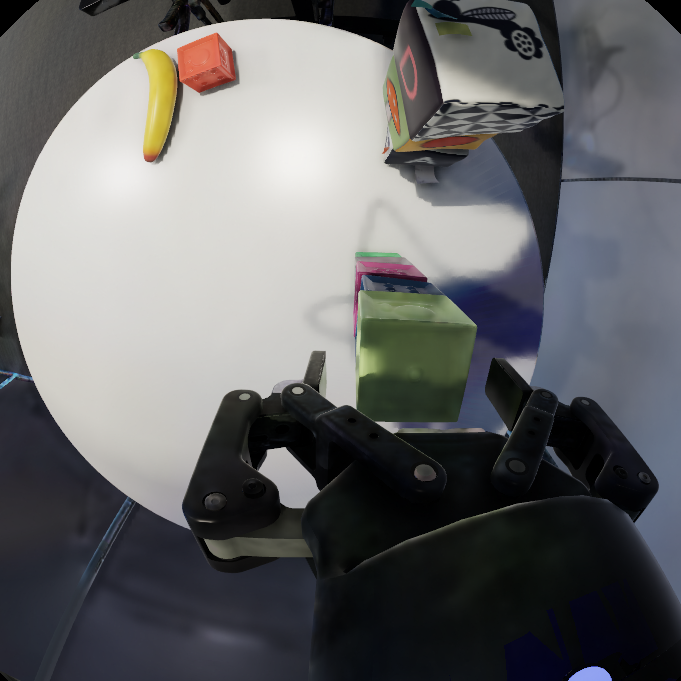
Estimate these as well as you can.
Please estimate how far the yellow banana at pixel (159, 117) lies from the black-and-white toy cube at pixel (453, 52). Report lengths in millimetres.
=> About 357 mm.
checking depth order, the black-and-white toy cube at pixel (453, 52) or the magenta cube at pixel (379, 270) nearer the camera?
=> The black-and-white toy cube.
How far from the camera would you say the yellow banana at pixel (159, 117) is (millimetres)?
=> About 289 mm.
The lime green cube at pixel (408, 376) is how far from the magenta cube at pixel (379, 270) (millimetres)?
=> About 134 mm.
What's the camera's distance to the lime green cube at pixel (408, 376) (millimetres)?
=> About 148 mm.
